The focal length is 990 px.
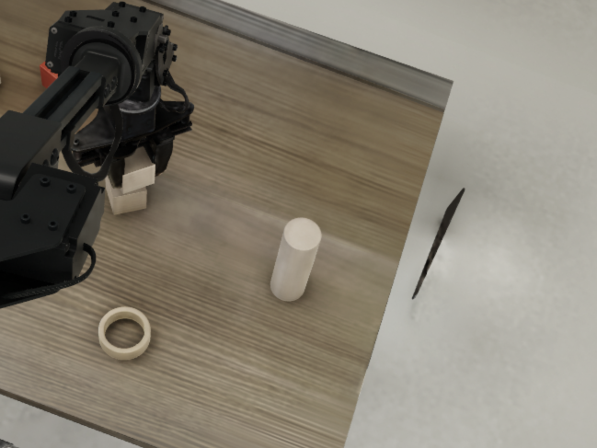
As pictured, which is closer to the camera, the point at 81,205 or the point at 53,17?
the point at 81,205

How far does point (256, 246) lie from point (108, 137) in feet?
0.54

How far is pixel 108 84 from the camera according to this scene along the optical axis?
0.59 meters

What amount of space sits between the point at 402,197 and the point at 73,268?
50.2cm

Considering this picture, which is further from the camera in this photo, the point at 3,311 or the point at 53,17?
the point at 53,17

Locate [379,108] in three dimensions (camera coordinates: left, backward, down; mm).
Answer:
(-77, -945, -109)

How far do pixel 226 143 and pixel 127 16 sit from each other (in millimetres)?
257

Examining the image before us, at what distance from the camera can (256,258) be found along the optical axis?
2.776 feet

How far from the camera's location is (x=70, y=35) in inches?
24.18

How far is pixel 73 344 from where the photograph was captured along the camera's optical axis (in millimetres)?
784

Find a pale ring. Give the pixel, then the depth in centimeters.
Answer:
[145, 341], 77.8 centimeters

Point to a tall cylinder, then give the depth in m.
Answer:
(297, 246), 0.754 m

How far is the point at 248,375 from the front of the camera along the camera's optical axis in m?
0.79

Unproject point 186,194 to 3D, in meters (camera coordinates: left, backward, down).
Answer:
(0.098, -0.868, -0.025)

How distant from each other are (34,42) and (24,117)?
17.90 inches

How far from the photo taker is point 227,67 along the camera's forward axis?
37.15 inches

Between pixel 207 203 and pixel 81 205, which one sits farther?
pixel 207 203

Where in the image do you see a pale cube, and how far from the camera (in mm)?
[132, 199], 835 mm

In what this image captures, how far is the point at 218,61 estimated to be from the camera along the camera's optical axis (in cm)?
94.6

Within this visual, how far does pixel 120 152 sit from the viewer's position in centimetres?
77.1
